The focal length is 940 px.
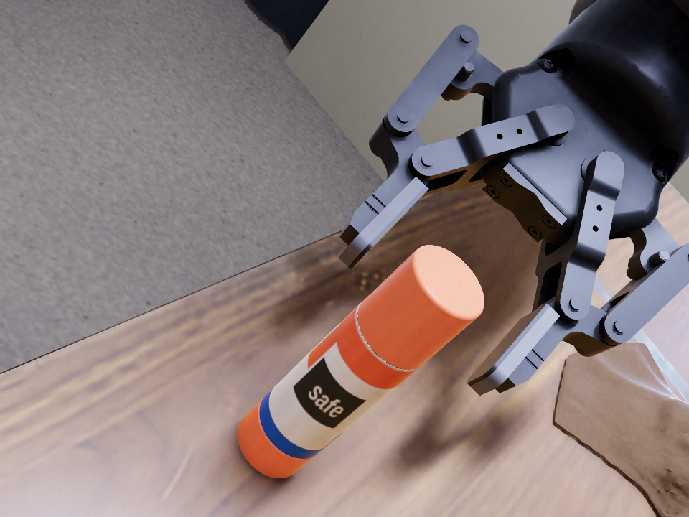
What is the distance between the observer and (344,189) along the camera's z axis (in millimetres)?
2074

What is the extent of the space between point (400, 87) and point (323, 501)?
1830 millimetres

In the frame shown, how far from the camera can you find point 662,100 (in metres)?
0.36

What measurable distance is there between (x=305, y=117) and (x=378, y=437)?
6.016 ft

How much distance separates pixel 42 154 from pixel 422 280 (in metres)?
1.45

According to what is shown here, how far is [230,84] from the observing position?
206.2 centimetres

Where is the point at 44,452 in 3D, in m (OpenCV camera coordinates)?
(-0.091, 0.058, 0.283)

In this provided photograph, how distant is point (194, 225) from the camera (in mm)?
1717

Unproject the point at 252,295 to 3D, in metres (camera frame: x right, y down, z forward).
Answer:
(-0.037, 0.015, 0.378)

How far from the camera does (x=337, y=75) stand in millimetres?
2181

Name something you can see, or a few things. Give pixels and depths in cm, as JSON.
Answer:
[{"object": "orange glue stick", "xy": [303, 403], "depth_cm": 30.3}]

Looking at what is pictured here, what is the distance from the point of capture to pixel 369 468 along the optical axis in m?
0.36

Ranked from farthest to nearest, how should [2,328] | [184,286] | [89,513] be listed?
[184,286] > [2,328] > [89,513]

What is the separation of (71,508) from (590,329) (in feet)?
0.64

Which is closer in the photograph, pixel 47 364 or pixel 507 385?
pixel 47 364

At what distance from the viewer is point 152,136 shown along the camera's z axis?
179.9 cm

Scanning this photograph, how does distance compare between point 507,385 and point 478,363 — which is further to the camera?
point 478,363

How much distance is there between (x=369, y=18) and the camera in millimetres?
2094
